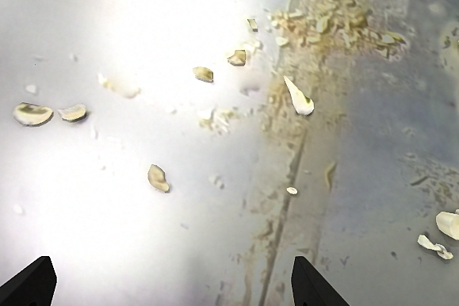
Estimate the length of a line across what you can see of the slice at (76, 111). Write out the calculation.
True size ≈ 2.2 cm
Endpoints: (59, 115), (86, 109)
Apparent size = √((86 - 59)² + (115 - 109)²) = 28 px
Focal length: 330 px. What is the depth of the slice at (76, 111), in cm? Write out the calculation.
Distance = focal length × true size / apparent size = 330 × 2.2 / 28 = 25.9 cm
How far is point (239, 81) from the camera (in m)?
0.274
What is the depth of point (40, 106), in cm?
26.6
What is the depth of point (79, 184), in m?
0.253
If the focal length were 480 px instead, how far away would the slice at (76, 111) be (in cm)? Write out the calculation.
Distance = focal length × true size / apparent size = 480 × 2.2 / 28 = 37.7 cm
